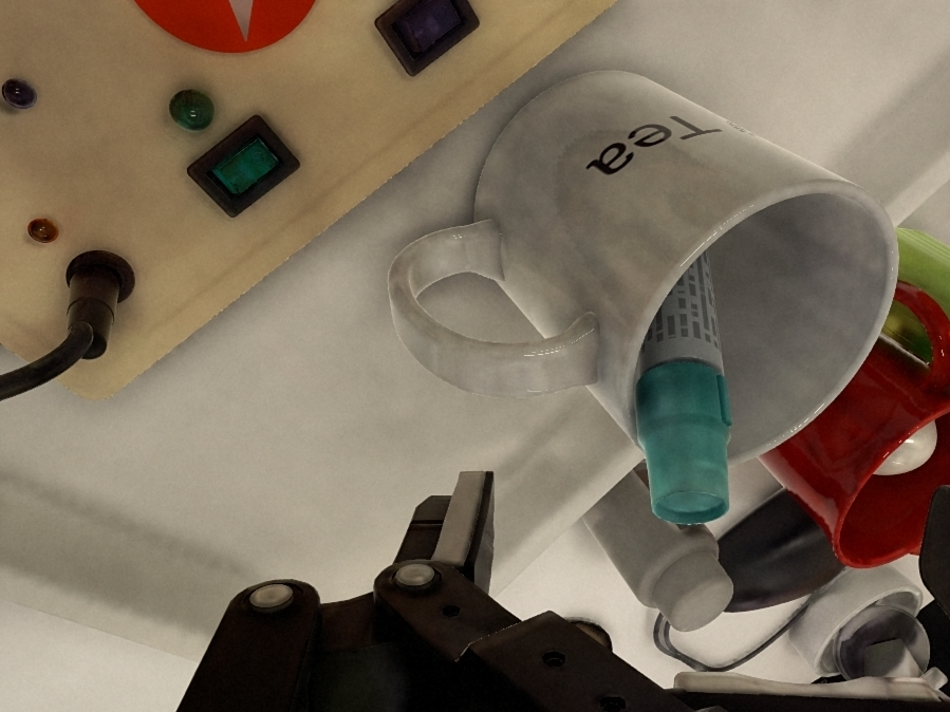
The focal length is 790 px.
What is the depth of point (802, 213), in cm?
22.2
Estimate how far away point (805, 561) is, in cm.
41.0
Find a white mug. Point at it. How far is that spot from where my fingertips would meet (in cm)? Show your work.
Where the fingertips would meet: pixel (698, 492), depth ~ 16.9 cm
White mug: pixel (593, 273), depth ~ 18.9 cm
Ahead = object depth - fingertip depth = 18.9 - 16.9 = 2.0 cm
Right of the fingertips ~ -2.1 cm
Down from the fingertips ~ -5.0 cm
Straight-line distance = sqrt(ahead**2 + right**2 + down**2) = sqrt(2.0**2 + (-2.1)**2 + (-5.0)**2) = 5.8 cm
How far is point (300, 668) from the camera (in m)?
0.093
